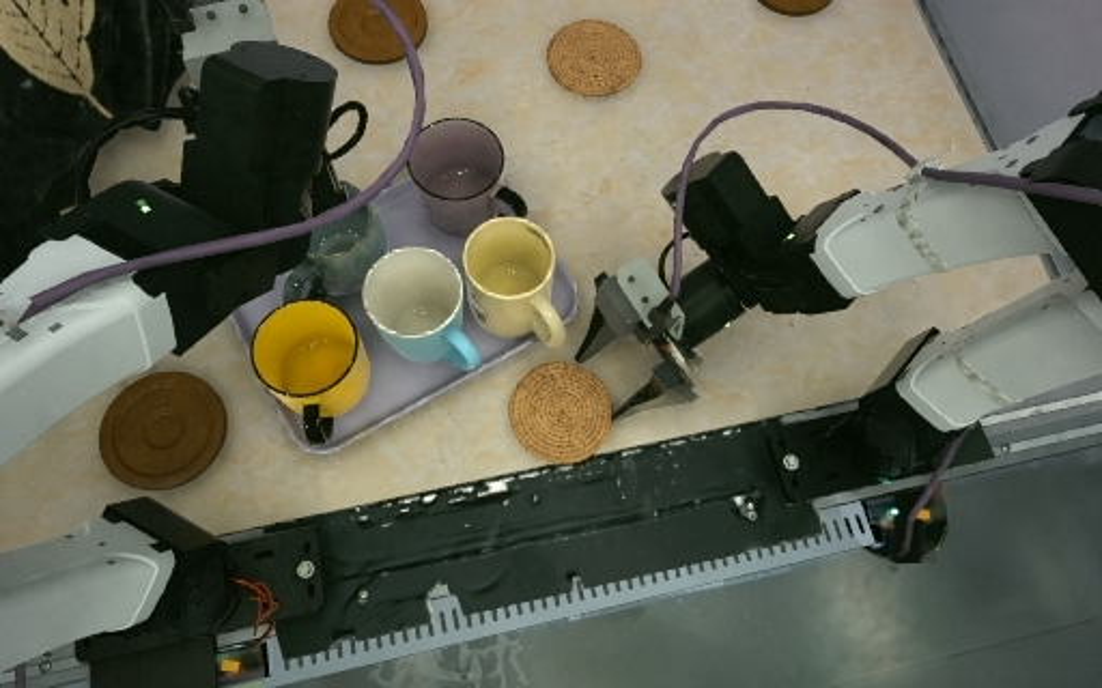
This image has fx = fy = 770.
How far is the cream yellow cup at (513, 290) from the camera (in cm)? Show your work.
True span ≈ 11.3 cm
Edge pixels: (503, 217), (519, 334)
Span in the image = sqrt((519 - 503)^2 + (334 - 217)^2) = 118 px
Depth = focal length * true span / span in the image = 770 * 11.3 / 118 = 73.7 cm
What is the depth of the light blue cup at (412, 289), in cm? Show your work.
True span ≈ 10.4 cm
Edge pixels: (402, 247), (429, 361)
Span in the image = sqrt((429 - 402)^2 + (361 - 247)^2) = 117 px
Depth = focal length * true span / span in the image = 770 * 10.4 / 117 = 68.4 cm
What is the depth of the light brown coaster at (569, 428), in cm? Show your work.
True span ≈ 9.7 cm
Edge pixels: (514, 390), (606, 436)
Span in the image = sqrt((606 - 514)^2 + (436 - 390)^2) = 103 px
Depth = focal length * true span / span in the image = 770 * 9.7 / 103 = 72.5 cm
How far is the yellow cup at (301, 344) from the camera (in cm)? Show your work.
True span ≈ 11.1 cm
Edge pixels: (274, 309), (351, 408)
Span in the image = sqrt((351 - 274)^2 + (408 - 309)^2) = 125 px
Depth = focal length * true span / span in the image = 770 * 11.1 / 125 = 68.4 cm
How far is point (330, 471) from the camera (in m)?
0.701
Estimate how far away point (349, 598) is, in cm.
66.1
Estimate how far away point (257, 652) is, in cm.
64.3
